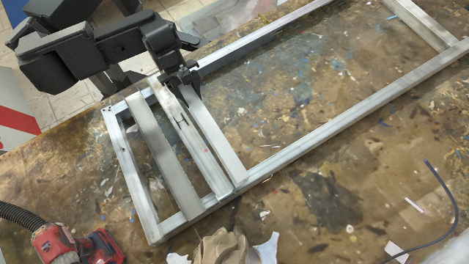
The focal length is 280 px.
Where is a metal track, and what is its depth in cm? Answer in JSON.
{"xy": [160, 141], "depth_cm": 82.8}
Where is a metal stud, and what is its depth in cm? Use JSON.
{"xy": [196, 144], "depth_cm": 77.7}
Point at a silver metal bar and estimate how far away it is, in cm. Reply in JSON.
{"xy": [135, 191], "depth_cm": 76.9}
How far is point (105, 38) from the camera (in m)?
0.645
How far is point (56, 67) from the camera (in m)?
0.633
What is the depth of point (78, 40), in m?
0.615
